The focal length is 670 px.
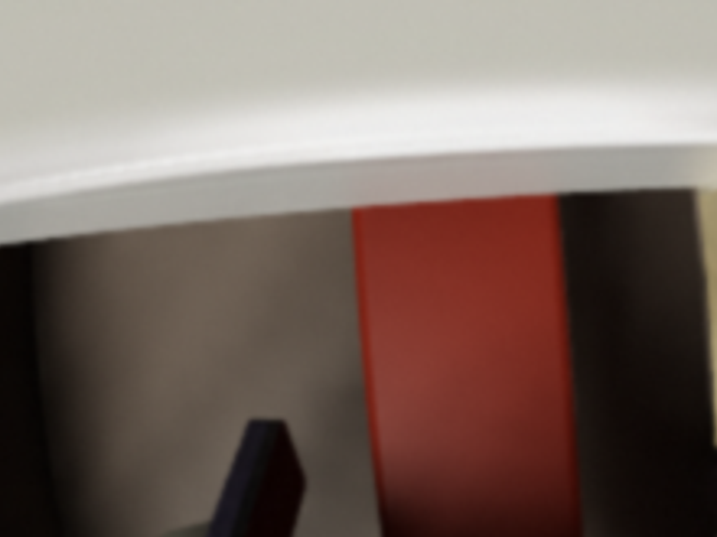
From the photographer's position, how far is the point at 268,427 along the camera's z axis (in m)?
0.123

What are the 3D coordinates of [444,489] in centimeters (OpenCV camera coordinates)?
(1.5, 4.2, 12.0)

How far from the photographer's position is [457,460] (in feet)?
0.395

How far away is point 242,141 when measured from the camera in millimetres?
56

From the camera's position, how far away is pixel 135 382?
1.259 feet

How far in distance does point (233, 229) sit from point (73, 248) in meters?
0.108

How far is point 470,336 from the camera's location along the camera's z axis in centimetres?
12.1

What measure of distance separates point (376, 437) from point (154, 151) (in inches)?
3.17

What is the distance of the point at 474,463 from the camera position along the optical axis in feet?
0.393

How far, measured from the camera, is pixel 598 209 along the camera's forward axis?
0.754 feet

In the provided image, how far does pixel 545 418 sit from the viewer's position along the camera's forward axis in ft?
0.389

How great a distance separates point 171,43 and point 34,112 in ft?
0.050

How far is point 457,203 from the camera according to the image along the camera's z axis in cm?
12.3

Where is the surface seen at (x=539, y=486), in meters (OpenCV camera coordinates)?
(0.033, 0.042, 0.118)

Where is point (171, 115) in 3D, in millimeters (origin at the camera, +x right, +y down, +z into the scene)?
(-17, -13, 57)
